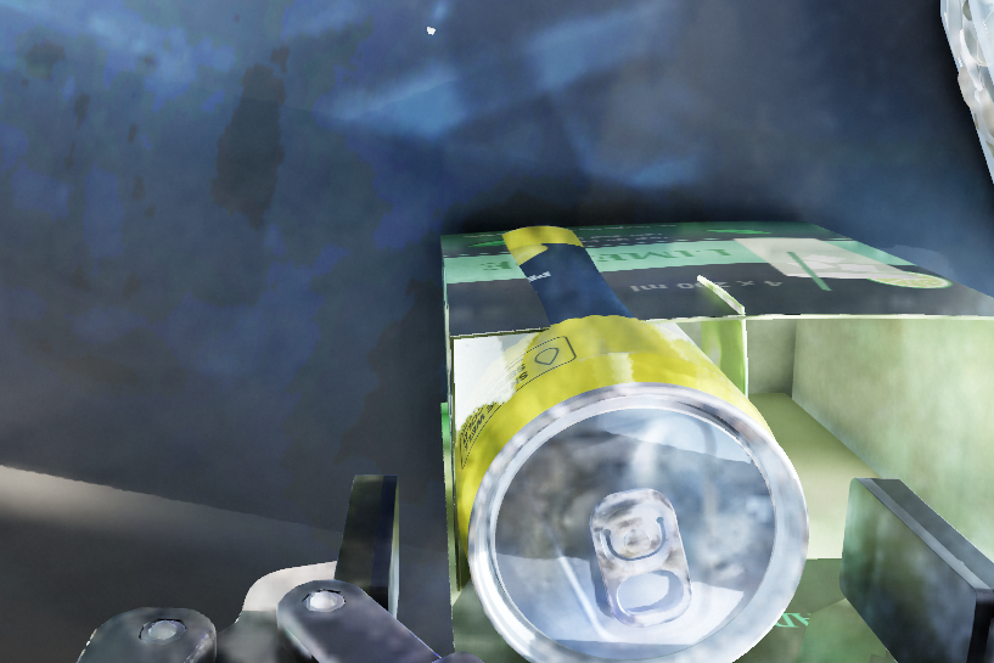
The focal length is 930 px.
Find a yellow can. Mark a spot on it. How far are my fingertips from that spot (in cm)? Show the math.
Where the fingertips would meet: pixel (608, 503), depth ≈ 16.8 cm
Yellow can: pixel (611, 428), depth ≈ 14.5 cm
Forward = object depth - fingertip depth = 14.5 - 16.8 = -2.3 cm
Right of the fingertips ≈ -0.4 cm
Down from the fingertips ≈ -1.6 cm
Straight-line distance = √(forward² + right² + down²) = √((-2.3)² + (-0.4)² + (-1.6)²) = 2.8 cm
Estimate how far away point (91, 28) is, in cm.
26.8
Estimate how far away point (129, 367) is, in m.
0.30
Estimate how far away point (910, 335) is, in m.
0.22
